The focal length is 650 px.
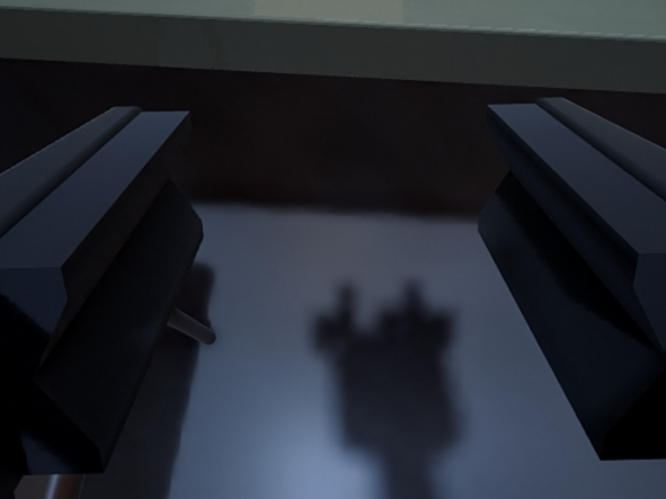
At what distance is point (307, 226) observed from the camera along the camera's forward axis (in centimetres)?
101.6

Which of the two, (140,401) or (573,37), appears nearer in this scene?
(573,37)

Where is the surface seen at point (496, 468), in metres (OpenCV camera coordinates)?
(0.229, 0.305, 0.914)

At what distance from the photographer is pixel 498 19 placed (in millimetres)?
250

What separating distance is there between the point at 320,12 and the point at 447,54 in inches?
2.20

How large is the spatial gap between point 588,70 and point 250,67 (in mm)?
145

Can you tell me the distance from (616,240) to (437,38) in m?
0.217

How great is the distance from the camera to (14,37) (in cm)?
27.6

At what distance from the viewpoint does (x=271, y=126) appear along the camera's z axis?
106.5 centimetres

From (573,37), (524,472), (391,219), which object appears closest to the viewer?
(573,37)

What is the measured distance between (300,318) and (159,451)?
27.2cm

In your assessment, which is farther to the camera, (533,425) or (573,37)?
(533,425)

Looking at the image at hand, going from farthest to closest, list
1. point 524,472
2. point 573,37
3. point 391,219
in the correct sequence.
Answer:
1. point 391,219
2. point 524,472
3. point 573,37

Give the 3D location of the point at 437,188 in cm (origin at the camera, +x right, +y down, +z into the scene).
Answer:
(16.8, -9.8, 103.1)

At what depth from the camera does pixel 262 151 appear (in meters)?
1.053

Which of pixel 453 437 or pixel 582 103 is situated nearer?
pixel 453 437

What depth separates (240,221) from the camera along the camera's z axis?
102.0 centimetres

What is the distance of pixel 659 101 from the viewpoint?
1068mm

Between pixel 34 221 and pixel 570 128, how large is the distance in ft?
0.217

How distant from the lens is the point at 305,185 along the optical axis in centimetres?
103.5

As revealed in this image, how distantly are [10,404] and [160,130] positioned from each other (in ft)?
0.146

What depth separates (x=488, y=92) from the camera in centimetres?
107.7

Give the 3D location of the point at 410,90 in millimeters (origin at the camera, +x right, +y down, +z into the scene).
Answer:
(131, -268, 1080)
